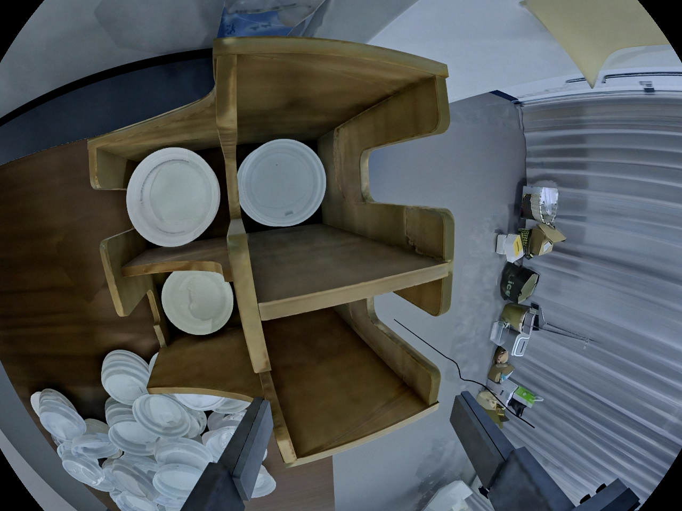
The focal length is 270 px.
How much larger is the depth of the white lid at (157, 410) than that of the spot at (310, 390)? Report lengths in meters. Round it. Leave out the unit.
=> 0.06
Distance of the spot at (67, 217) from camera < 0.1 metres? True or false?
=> false
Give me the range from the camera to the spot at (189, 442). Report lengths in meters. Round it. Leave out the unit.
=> 0.26
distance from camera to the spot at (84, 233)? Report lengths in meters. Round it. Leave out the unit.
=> 0.22
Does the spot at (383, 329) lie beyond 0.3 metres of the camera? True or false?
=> false
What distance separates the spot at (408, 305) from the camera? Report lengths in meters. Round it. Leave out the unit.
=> 1.79
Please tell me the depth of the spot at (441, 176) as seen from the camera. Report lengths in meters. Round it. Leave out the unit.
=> 1.68
